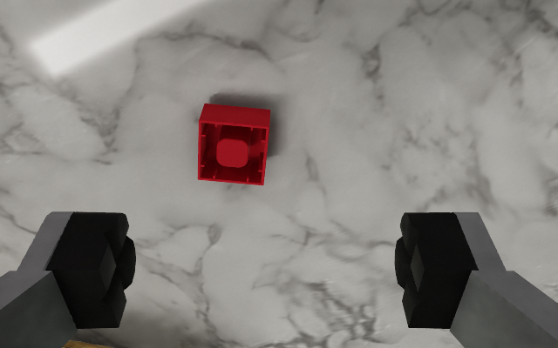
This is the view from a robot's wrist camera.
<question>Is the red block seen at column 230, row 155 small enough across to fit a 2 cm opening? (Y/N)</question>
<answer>N</answer>
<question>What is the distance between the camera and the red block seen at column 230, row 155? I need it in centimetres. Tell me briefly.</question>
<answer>Close to 23.0 cm.</answer>
